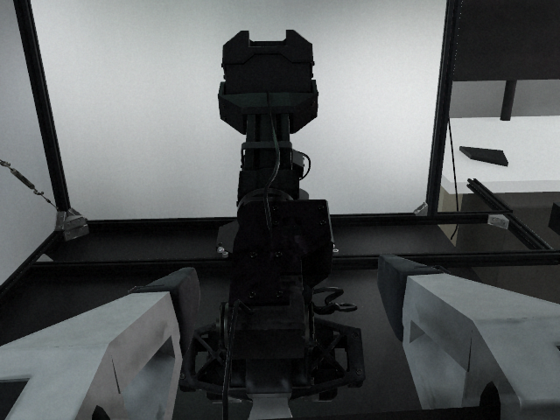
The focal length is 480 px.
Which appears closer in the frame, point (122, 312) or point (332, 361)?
point (122, 312)

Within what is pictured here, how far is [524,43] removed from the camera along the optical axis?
5.340 feet

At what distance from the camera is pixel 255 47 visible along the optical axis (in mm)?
511

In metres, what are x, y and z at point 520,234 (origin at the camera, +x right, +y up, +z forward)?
(0.445, -0.046, 0.884)

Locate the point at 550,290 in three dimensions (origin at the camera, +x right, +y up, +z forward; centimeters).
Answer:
(78.4, -23.2, 138.1)

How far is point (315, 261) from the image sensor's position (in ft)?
1.078

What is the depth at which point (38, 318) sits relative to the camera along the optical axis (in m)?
0.686

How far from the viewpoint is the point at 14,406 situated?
0.268ft

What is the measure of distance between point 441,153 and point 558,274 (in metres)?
0.742

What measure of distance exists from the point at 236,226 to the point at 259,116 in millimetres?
447

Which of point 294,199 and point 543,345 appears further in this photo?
point 294,199

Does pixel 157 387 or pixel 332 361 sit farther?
pixel 332 361

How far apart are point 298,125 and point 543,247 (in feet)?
1.888

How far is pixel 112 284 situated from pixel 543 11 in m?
1.614

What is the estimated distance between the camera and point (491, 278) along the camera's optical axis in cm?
140.0

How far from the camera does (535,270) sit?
1.355 m

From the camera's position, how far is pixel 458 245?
1.644 meters
